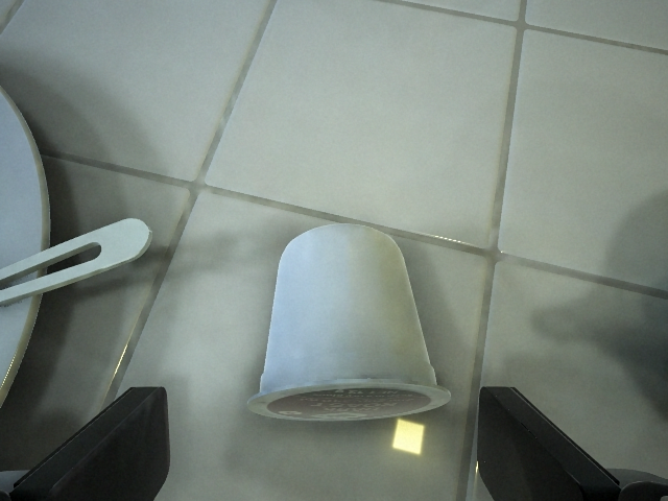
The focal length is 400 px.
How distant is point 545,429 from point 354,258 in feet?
0.175

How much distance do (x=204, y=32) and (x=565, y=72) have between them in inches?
6.15

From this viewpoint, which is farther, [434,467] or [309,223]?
[309,223]

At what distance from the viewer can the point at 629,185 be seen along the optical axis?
0.150 m

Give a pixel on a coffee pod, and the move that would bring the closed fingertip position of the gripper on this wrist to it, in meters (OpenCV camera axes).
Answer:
(332, 292), offset (0.002, -0.030, -0.005)

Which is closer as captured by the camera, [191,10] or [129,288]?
[129,288]

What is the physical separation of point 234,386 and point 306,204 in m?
0.068

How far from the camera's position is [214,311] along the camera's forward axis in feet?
0.439

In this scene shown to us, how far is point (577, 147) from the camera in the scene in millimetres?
156

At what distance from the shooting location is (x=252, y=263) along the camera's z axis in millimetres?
140

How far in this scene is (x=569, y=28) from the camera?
0.177 meters

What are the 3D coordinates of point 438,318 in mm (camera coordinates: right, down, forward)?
(35, 23, 133)

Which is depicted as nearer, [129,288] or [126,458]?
[126,458]

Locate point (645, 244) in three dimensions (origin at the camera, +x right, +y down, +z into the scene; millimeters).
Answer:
(112, -2, 143)

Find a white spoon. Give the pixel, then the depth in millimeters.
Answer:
(118, 240), 110 millimeters

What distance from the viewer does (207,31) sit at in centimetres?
17.5

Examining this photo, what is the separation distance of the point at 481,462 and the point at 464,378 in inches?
1.52

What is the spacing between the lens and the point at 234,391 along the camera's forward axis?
0.412 feet

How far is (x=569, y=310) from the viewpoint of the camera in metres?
0.134
